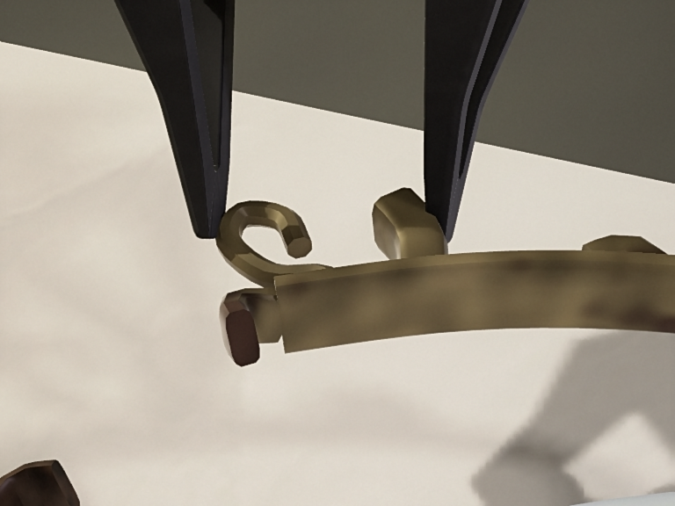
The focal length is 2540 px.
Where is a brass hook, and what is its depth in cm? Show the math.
Position in the image: (383, 289)
Endpoints: (253, 282), (662, 250)
Span in pixels = √((662 − 253)² + (282 − 250)²) = 410 px
Actual span ≈ 8.8 cm
Distance = focal length × actual span / span in pixels = 2540 × 8.8 / 410 = 54.5 cm
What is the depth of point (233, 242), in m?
0.555
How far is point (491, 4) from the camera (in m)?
0.524
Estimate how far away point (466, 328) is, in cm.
53.5
